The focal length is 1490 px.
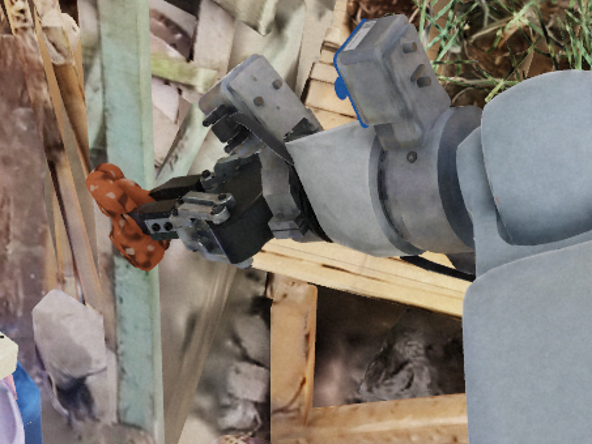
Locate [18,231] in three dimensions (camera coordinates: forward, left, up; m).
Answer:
(1.502, 0.279, -0.010)

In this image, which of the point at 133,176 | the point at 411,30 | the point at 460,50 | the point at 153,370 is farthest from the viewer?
the point at 460,50

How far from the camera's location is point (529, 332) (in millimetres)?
638

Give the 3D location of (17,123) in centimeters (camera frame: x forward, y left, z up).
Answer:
(144.5, 27.0, 9.6)

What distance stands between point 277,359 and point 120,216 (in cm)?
68.7

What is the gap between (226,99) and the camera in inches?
31.25

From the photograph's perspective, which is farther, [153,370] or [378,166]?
[153,370]

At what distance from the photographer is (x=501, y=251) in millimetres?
695

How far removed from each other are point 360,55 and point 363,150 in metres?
0.059

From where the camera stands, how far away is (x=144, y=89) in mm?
1121

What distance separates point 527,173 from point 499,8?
0.958m

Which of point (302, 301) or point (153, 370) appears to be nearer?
point (153, 370)

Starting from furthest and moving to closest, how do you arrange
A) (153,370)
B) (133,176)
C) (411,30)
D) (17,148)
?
(17,148), (153,370), (133,176), (411,30)

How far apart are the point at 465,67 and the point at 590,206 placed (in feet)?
2.994

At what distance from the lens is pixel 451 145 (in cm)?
74.9

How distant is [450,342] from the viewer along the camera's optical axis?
1784mm

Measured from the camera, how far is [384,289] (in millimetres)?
1479

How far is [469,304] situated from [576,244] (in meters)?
0.055

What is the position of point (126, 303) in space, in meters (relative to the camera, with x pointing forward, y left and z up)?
(1.302, 0.148, -0.071)

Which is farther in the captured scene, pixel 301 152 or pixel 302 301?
pixel 302 301

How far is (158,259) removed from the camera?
91.3 centimetres

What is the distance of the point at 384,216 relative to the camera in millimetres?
769

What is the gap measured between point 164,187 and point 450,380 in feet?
3.023
